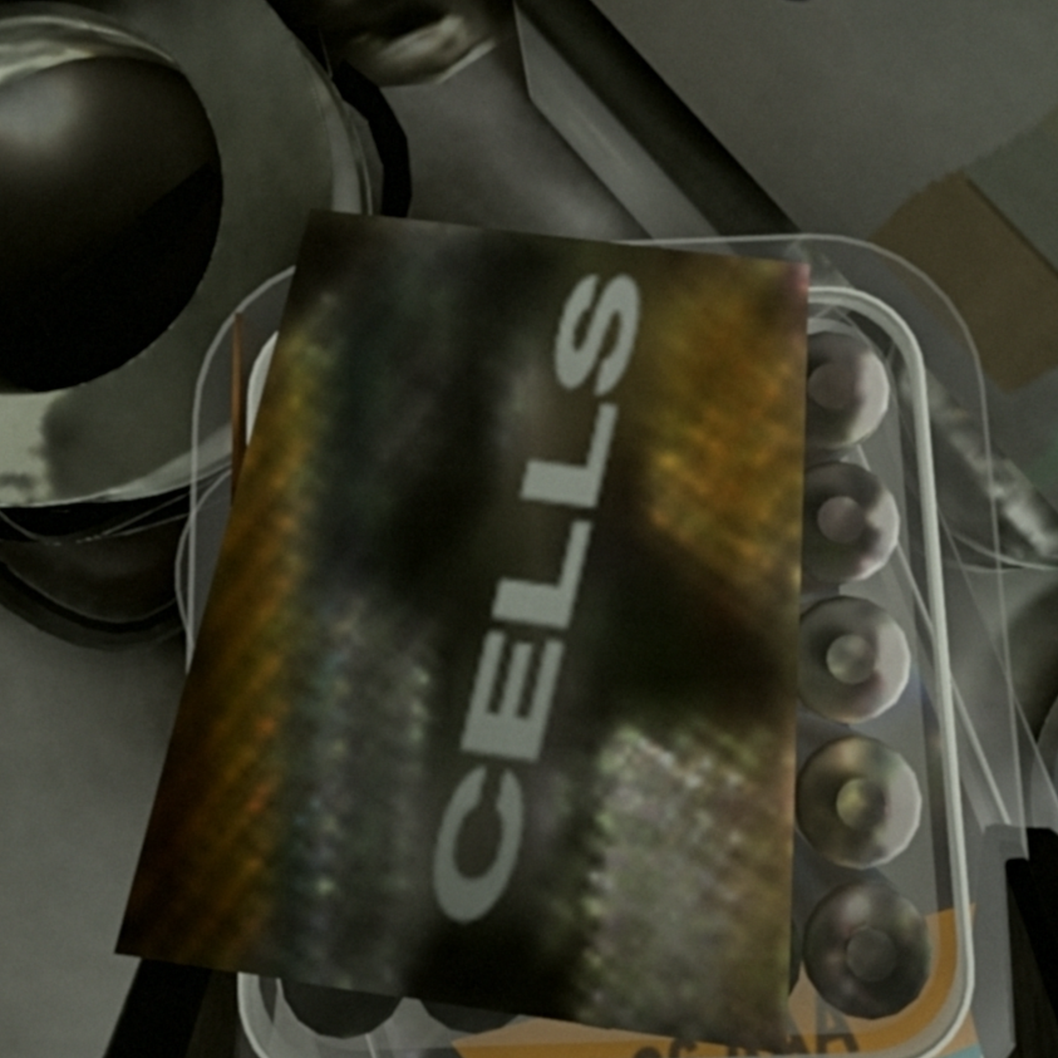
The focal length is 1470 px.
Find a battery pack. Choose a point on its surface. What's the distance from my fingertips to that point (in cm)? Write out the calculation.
Where the fingertips would meet: at (621, 864), depth ≈ 13.7 cm
Battery pack: at (716, 615), depth ≈ 11.5 cm
Ahead = object depth - fingertip depth = 11.5 - 13.7 = -2.2 cm
Right of the fingertips ≈ 0.7 cm
Down from the fingertips ≈ -2.8 cm
Straight-line distance = sqrt(ahead^2 + right^2 + down^2) = sqrt((-2.2)^2 + 0.7^2 + (-2.8)^2) = 3.6 cm
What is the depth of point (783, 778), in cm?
11.2
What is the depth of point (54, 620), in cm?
19.6
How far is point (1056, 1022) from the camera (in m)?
0.11
